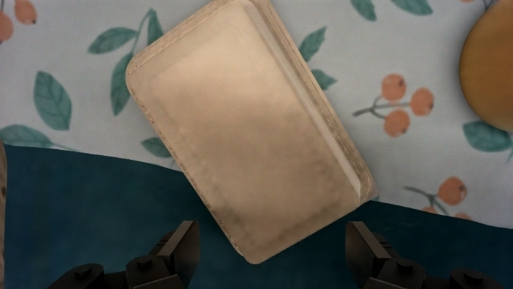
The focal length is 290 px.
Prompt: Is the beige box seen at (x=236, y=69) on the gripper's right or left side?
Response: That's left.

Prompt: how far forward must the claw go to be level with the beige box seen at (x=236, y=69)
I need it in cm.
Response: About 2.9 cm along the axis.

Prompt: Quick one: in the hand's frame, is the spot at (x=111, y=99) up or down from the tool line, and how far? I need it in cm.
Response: The gripper should go 7.1 cm up.

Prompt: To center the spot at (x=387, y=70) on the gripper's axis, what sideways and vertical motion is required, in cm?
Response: The gripper should go 8.3 cm right and 9.1 cm up.

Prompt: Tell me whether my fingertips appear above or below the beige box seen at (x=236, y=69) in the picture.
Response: The fingertips appear below the beige box seen at (x=236, y=69) in the picture.

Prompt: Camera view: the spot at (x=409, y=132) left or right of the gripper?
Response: Looks like right.

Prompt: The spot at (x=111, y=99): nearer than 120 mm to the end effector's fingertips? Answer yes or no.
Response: no

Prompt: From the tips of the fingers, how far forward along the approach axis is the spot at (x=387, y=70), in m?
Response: About 0.081 m along the axis.

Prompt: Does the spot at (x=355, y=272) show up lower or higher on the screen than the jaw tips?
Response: The spot at (x=355, y=272) is lower in the shot.

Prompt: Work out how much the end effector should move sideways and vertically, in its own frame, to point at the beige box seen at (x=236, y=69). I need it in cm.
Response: Shift 2.0 cm left and 8.6 cm up.

